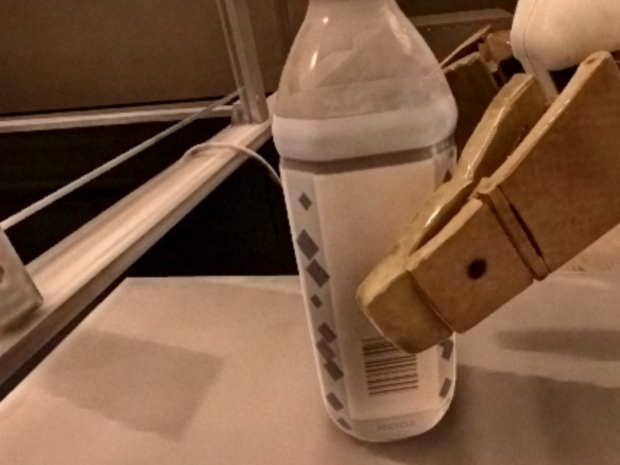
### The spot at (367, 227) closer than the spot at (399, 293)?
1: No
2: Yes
1

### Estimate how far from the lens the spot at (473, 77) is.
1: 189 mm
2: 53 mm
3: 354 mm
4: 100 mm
1

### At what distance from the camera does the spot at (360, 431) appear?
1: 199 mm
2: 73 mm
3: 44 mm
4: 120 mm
1

